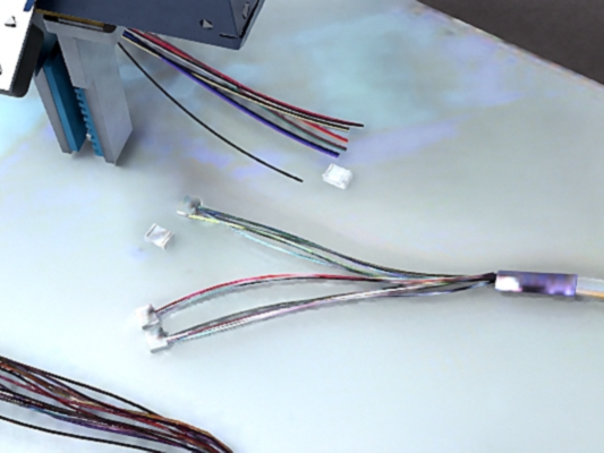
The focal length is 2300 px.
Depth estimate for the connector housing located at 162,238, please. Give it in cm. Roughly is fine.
Roughly 81 cm.
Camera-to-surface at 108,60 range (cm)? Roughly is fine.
Roughly 80 cm.
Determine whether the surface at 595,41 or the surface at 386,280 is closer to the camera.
The surface at 386,280.
